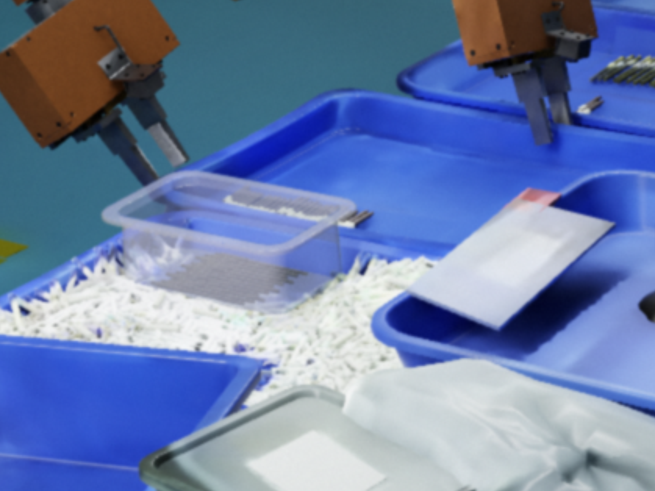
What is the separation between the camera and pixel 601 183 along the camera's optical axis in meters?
2.00

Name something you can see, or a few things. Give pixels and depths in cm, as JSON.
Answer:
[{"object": "clear plastic box", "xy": [269, 285], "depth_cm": 204.8}]

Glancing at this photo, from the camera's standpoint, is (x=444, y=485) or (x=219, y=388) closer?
(x=444, y=485)

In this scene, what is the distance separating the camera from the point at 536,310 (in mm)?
1877

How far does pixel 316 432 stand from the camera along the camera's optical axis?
1.64 meters

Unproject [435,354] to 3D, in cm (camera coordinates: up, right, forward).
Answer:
(-7.0, 6.9, 172.8)

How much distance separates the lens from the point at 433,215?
2269 millimetres

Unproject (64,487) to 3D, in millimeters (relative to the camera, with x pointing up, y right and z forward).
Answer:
(-165, -179, 1835)

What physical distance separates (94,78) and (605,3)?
707 millimetres

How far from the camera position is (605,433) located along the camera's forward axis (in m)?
1.57

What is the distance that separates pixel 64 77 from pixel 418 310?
45.8 cm

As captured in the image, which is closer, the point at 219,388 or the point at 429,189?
the point at 219,388

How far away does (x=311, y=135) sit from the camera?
7.982ft

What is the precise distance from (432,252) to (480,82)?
534 mm

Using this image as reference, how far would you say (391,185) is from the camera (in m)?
2.34

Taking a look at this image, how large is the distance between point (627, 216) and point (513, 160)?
0.37 meters

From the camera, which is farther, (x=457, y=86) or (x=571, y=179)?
(x=457, y=86)

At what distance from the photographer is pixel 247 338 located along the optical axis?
2022mm
